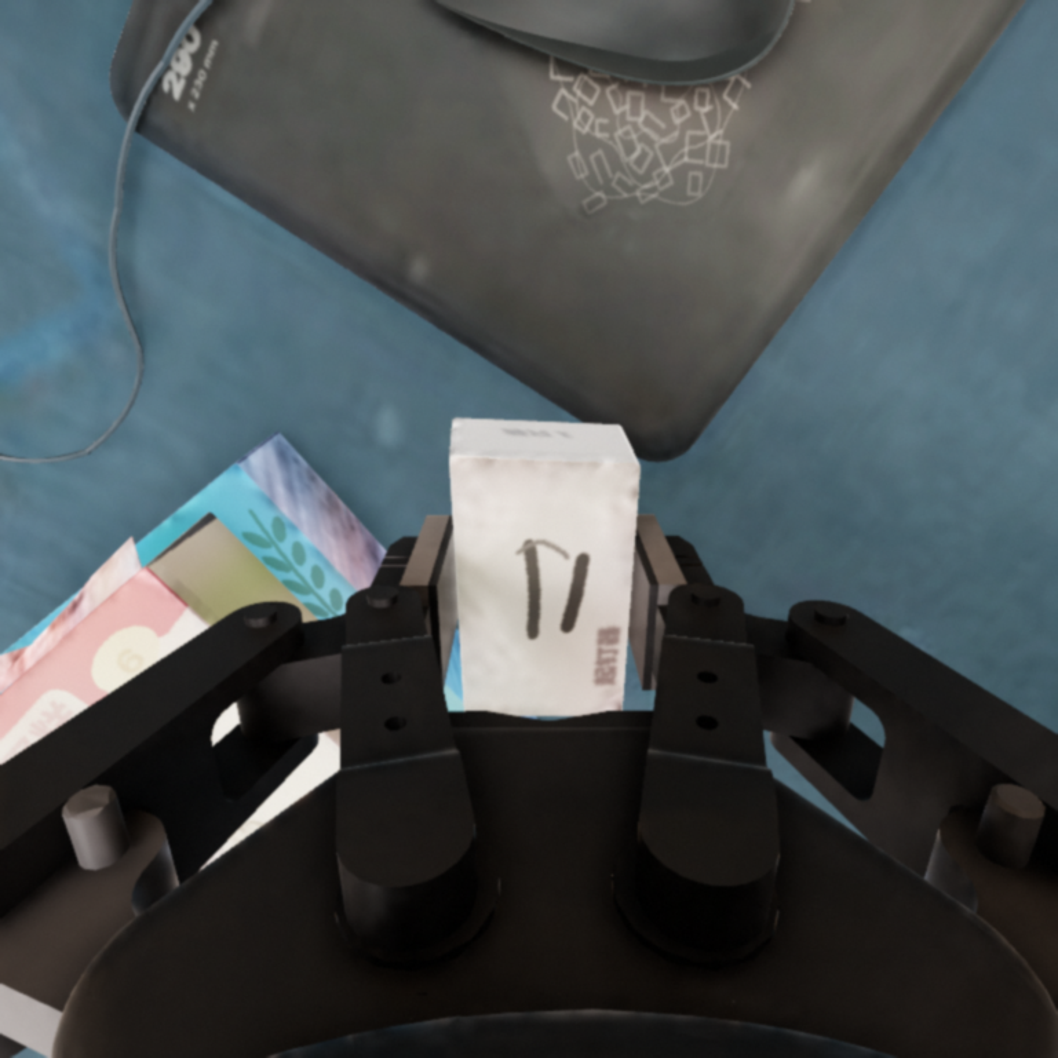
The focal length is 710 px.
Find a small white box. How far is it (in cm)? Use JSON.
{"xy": [565, 588], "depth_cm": 14.3}
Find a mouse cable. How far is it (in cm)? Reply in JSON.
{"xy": [130, 327], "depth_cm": 25.0}
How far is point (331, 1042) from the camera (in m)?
0.032
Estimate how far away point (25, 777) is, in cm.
7.9
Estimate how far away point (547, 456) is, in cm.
13.4
